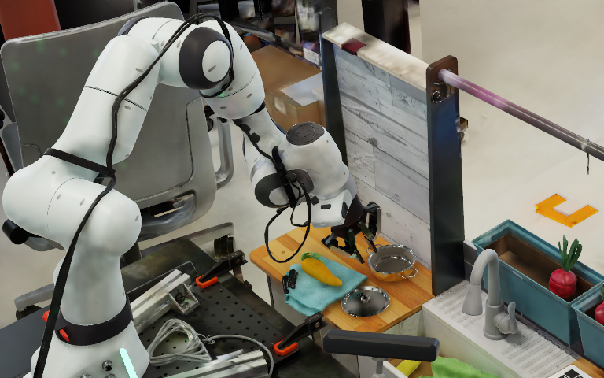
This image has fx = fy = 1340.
Which has the larger depth value, the silver container at pixel (389, 256) or the grey faucet at pixel (471, 309)?
silver container

Depth estimate for the point at (507, 157), please. [m] Roughly is fine. Just the number.
4.1

What depth does the camera see the red radish at pixel (565, 286) at (m)? Roughly is fine. Just the number.
2.4

